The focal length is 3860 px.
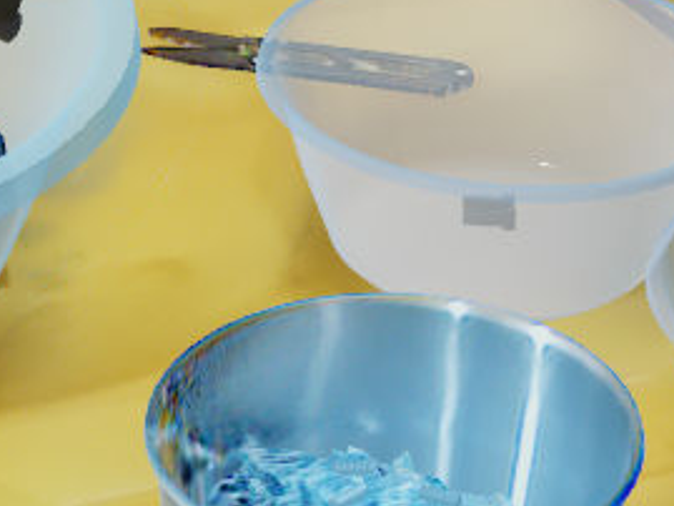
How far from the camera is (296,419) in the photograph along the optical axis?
40.75 inches

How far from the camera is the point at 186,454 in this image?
100.8 cm

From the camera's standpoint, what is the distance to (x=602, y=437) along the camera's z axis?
3.286 ft

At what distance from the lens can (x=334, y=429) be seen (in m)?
1.040

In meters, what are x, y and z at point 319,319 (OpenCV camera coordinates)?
(-0.005, 0.018, 1.025)

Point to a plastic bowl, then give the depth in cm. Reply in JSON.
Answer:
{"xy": [392, 111], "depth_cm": 120.2}

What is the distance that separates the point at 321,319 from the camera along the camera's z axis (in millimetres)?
1025

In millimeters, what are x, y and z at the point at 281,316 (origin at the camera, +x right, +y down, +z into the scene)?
(-15, 17, 1020)

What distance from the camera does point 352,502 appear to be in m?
1.021

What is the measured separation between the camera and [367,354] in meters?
1.032

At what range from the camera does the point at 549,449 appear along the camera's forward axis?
1023mm
